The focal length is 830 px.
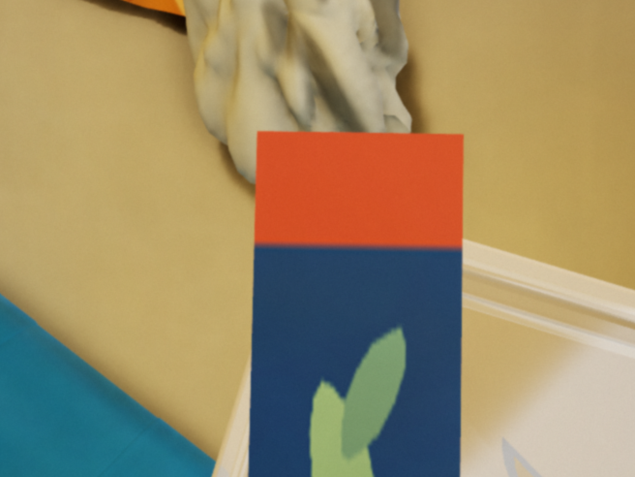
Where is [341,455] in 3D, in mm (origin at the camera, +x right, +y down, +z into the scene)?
(2, 20, 77)

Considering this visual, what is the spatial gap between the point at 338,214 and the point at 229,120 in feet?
0.323

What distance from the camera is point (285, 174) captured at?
7.8 cm

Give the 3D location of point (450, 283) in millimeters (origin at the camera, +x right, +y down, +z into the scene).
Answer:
(12, 4, 77)

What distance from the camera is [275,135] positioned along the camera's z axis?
0.256 ft

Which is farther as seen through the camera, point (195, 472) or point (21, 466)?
point (195, 472)

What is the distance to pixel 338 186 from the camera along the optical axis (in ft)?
0.255

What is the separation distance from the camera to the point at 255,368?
0.254ft

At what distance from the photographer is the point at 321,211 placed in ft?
0.255

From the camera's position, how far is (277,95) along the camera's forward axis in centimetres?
16.7

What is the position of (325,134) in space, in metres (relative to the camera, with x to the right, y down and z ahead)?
(0.001, -0.010, 0.078)

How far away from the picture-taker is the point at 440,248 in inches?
3.03

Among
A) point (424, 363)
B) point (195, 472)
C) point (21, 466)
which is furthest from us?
point (195, 472)

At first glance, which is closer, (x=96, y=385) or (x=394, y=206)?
(x=394, y=206)

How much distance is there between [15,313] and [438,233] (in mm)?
137

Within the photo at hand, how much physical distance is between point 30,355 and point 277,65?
0.267ft

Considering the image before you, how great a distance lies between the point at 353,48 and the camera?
0.162m

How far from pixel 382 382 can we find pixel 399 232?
0.046 feet

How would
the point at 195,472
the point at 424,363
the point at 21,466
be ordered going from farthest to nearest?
the point at 195,472 → the point at 21,466 → the point at 424,363

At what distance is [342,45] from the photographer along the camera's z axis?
0.160 meters

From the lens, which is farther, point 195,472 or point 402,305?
point 195,472
